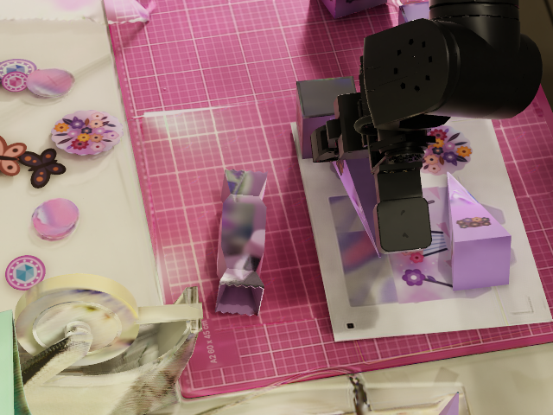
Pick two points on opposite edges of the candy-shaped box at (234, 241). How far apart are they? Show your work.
Actual span ≈ 4.4 cm
Opposite edges: (218, 241), (264, 243)
Span in pixels = √((264 - 218)² + (243 - 241)²) = 46 px
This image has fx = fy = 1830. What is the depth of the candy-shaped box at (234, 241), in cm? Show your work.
Distance from the camera = focal length · actual span / span in pixels = 1830 · 4.4 / 46 = 175.0 cm
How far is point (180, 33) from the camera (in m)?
2.037
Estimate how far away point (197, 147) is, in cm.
191.8
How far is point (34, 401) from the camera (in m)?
1.654
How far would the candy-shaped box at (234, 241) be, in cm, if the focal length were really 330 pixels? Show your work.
Distance from the camera = focal length · actual span / span in pixels = 330 · 4.4 / 46 = 31.6 cm
